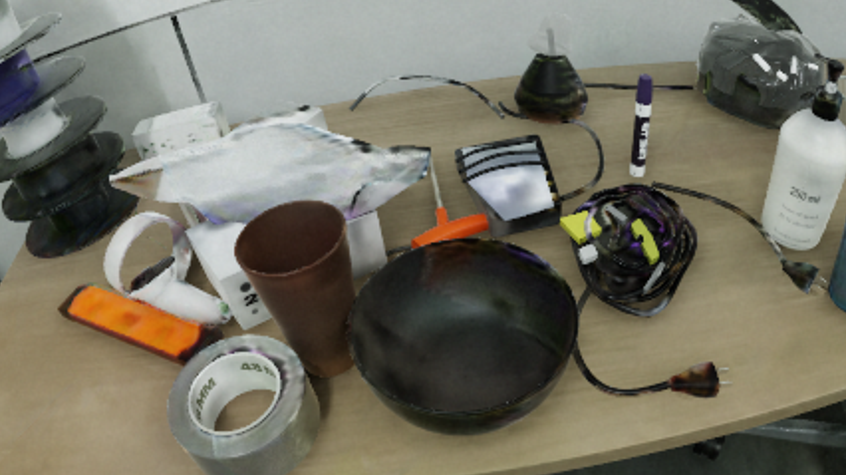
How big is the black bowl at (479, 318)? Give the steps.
Physical size ≈ 16.7 cm
Edges: (348, 337), (577, 337)
Size in the image = 577 − 348 = 229 px
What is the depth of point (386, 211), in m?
0.629
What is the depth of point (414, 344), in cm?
48.3
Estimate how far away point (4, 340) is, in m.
0.602
